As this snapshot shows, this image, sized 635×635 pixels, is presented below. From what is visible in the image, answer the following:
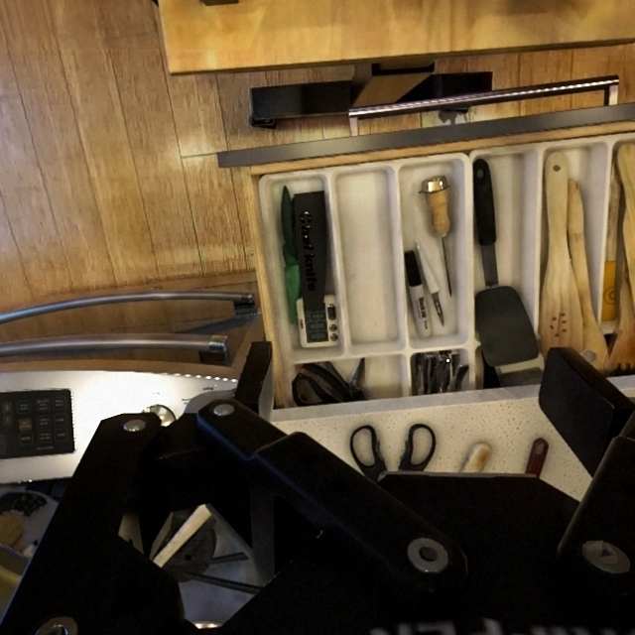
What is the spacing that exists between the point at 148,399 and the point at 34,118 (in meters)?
1.156

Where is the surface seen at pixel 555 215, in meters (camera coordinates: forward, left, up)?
(0.718, -0.339, 0.145)

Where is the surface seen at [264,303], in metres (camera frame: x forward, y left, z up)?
(0.696, 0.073, 0.020)

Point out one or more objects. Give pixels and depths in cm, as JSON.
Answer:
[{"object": "black knife sheath", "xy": [310, 222], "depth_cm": 73.5}, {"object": "drawer", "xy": [569, 124], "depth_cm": 60.1}]

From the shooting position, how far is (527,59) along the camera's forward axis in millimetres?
1356

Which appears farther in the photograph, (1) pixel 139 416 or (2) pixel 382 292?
(2) pixel 382 292

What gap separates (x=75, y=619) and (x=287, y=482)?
3.6 centimetres

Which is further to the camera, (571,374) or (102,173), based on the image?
(102,173)

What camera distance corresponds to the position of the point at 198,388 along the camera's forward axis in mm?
662

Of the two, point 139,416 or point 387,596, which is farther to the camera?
point 139,416

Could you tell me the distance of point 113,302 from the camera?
1.086 metres

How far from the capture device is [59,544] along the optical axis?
0.078 m

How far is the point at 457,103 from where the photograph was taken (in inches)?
24.64

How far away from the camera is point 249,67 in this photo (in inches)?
22.10

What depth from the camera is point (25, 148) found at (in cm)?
143.9

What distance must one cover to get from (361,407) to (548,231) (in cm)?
36.8

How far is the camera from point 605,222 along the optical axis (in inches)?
27.48

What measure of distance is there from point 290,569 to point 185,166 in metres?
1.500
